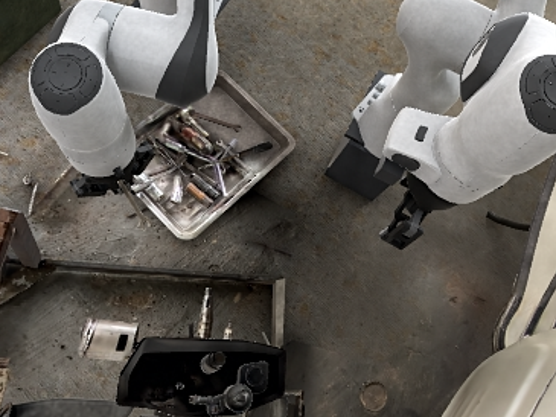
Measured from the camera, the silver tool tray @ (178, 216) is 117.2 cm away.
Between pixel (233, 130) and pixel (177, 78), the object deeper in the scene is pixel (233, 130).
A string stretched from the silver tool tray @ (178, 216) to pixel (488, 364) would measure 69.9 cm.
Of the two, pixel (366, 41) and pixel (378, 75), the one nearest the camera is pixel (378, 75).
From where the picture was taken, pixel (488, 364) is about 83.8 cm away.
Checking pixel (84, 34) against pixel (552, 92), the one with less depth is pixel (552, 92).
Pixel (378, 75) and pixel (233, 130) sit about 37.9 cm from each other.
